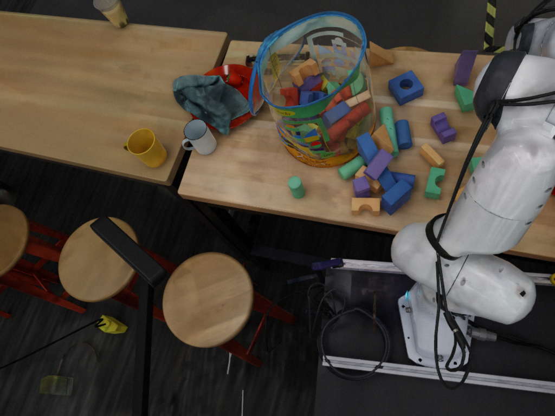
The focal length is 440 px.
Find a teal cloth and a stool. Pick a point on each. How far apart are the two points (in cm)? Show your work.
Teal cloth: pixel (224, 109), depth ≈ 135.8 cm
Stool: pixel (200, 294), depth ≈ 154.5 cm
Difference in the image plane ≈ 62.0 cm
Depth difference = 154.5 - 135.8 = 18.7 cm
Straight-line distance = √(difference in the image plane² + depth difference²) = √(62.0² + 18.7²) = 64.8 cm
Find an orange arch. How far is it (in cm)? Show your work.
Location: (308, 69)
Opposite edges: (292, 80), (317, 64)
Size in pixels = √((317 - 292)² + (80 - 64)²) = 30 px
True size ≈ 8.4 cm
Depth = focal length × true size / size in pixels = 440 × 8.4 / 30 = 123.2 cm
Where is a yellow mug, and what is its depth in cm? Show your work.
Location: (152, 156)
Opposite edges: (130, 134), (165, 159)
Size in pixels = √((165 - 130)² + (159 - 134)²) = 43 px
True size ≈ 12.8 cm
Depth = focal length × true size / size in pixels = 440 × 12.8 / 43 = 131.0 cm
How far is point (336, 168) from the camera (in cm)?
127.4
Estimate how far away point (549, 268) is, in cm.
202.7
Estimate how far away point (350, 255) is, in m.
2.22
